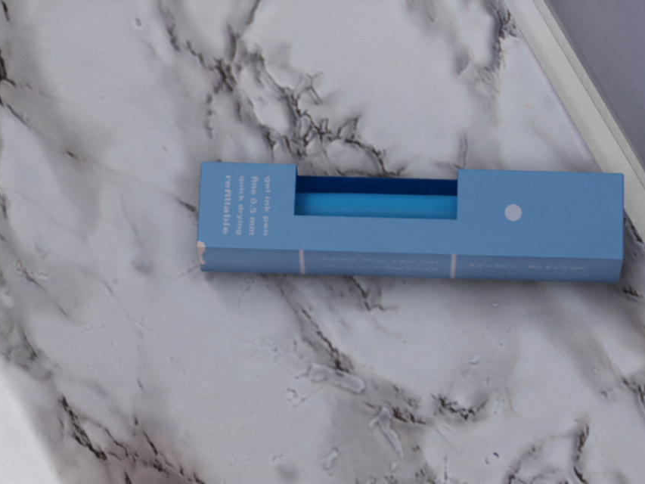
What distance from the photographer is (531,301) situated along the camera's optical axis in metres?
1.175

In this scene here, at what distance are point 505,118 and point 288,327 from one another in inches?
4.87

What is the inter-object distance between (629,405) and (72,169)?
0.795 ft

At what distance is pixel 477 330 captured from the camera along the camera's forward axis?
1.171 m

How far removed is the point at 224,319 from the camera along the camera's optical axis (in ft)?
3.856

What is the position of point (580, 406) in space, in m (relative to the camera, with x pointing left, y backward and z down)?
(-0.101, -1.160, 0.064)

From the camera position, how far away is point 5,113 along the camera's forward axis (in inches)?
47.47

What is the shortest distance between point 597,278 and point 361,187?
101 millimetres

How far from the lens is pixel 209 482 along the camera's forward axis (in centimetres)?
115.4

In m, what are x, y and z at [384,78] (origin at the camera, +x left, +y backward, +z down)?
(-0.025, -1.207, -0.066)

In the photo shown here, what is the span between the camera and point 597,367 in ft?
3.823

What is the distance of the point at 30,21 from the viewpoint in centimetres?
121.9

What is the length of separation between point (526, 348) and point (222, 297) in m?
0.122

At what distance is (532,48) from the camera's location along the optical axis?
122.3 centimetres
